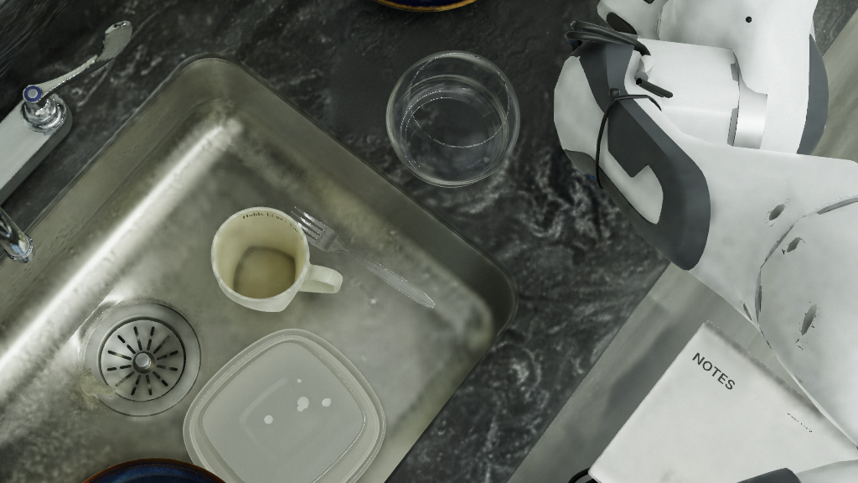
The sink drain strainer is roughly 8 cm across.
The width of the cream mug at pixel (250, 244) is 9 cm.
Of the sink drain strainer and the spout, the more distant from the viewpoint is the sink drain strainer.
Measured from the camera, the closer of the cream mug at pixel (250, 244) and the faucet handle is the faucet handle.
